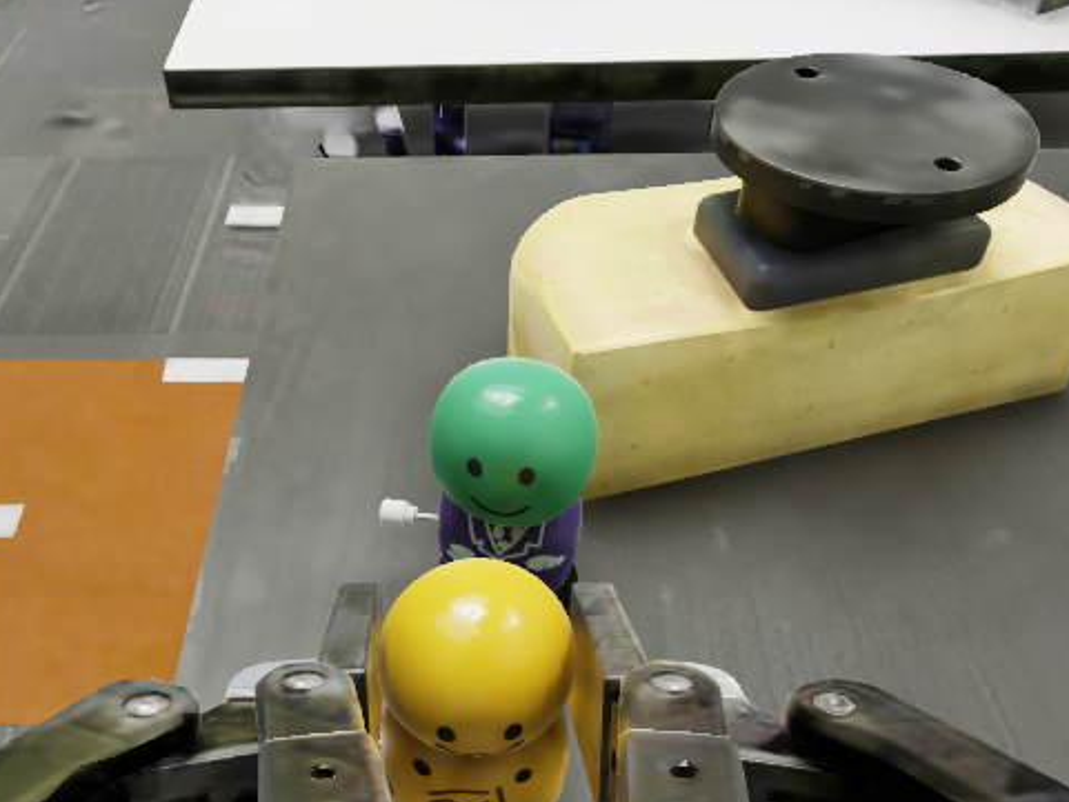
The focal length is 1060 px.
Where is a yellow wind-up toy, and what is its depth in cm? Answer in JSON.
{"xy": [476, 712], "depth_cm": 15.3}
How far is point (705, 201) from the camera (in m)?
0.259
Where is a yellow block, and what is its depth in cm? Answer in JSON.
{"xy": [947, 245], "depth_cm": 24.5}
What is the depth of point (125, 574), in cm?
124.3
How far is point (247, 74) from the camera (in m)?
0.662
